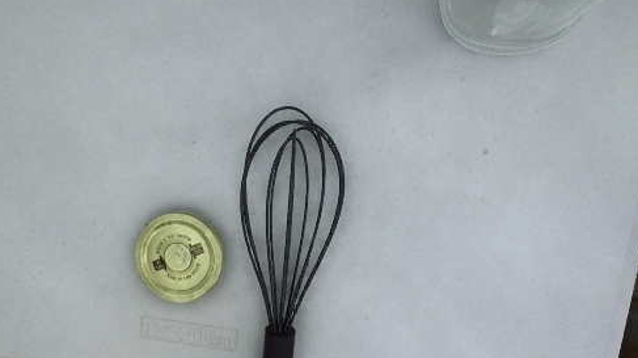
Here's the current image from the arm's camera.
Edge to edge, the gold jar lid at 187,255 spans 67 millimetres.
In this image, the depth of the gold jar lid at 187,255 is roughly 279 millimetres.
